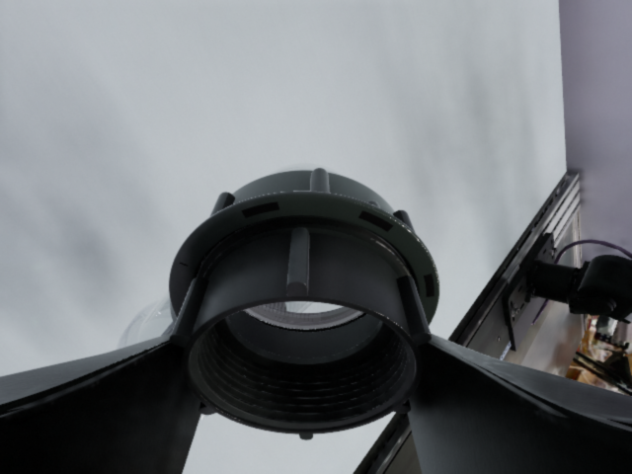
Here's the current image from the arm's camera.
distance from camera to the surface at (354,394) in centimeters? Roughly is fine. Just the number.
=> 9
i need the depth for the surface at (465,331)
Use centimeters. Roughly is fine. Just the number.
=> 53
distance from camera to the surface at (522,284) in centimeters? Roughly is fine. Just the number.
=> 59
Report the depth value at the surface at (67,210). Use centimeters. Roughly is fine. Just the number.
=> 19
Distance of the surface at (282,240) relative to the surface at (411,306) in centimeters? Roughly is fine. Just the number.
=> 3
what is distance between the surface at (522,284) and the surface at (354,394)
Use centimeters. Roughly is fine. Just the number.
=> 60
